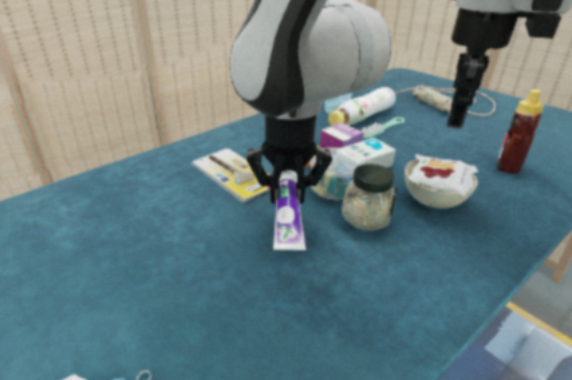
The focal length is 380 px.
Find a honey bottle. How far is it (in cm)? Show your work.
Location: (516, 161)
Edge pixels: (507, 173), (527, 114)
Apparent size = √((527 − 507)² + (173 − 114)²) = 62 px
True size ≈ 12.3 cm
Depth = focal length × true size ÷ apparent size = 380 × 12.3 ÷ 62 = 75.4 cm
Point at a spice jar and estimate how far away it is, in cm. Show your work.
Location: (363, 210)
Edge pixels: (343, 203), (392, 209)
Apparent size = √((392 − 343)² + (209 − 203)²) = 49 px
True size ≈ 7.6 cm
Depth = focal length × true size ÷ apparent size = 380 × 7.6 ÷ 49 = 58.9 cm
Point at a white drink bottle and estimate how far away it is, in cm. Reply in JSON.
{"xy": [363, 110], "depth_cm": 95.5}
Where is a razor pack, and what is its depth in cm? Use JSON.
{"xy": [227, 173], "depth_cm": 78.5}
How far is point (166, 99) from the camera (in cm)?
140.7
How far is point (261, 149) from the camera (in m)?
0.578
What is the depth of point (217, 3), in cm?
127.8
